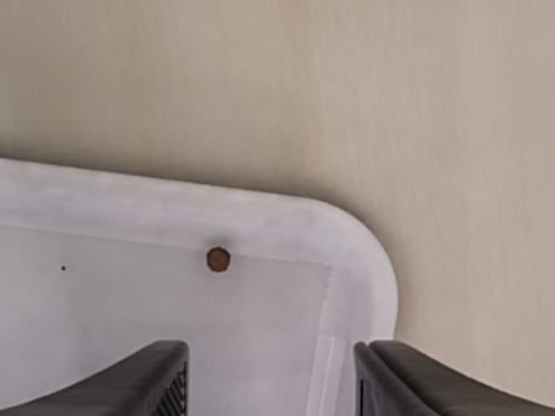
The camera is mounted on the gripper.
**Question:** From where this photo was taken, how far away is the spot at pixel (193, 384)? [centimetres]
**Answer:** 17.6 centimetres.

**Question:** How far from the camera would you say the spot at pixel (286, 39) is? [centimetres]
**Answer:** 16.1 centimetres.

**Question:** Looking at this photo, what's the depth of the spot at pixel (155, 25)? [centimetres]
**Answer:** 15.9 centimetres.

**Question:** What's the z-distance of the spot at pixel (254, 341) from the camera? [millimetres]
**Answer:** 174 millimetres.

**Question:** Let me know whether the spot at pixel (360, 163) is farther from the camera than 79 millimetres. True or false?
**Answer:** True.

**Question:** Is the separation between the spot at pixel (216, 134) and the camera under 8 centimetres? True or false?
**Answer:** False.

